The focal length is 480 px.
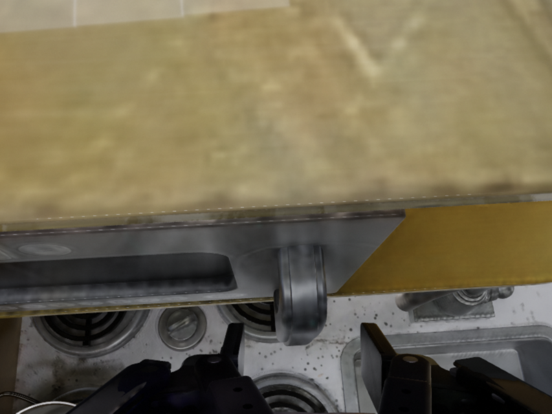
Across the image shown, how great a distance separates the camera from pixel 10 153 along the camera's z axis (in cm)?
13.8

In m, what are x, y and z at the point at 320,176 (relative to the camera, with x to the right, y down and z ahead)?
(0.013, -0.009, 0.138)

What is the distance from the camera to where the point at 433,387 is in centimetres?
14.3

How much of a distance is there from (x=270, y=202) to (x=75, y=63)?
0.250 feet

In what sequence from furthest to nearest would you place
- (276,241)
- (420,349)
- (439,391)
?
1. (420,349)
2. (276,241)
3. (439,391)

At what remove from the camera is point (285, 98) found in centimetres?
14.6

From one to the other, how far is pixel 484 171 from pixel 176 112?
0.092 metres

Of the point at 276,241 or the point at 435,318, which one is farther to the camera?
the point at 435,318

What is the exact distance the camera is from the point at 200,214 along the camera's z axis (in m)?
0.136

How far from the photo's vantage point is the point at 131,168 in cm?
13.7

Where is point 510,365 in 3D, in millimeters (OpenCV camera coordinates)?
(288, 194, 590)

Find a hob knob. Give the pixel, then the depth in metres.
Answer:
(176, 329), 0.511 metres

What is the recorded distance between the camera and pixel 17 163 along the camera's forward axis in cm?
13.7

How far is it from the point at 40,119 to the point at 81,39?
3.0 centimetres

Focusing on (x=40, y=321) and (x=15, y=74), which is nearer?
(x=15, y=74)

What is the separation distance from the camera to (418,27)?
15.5 cm

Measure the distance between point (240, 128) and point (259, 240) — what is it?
43 millimetres

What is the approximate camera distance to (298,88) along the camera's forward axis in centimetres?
14.7
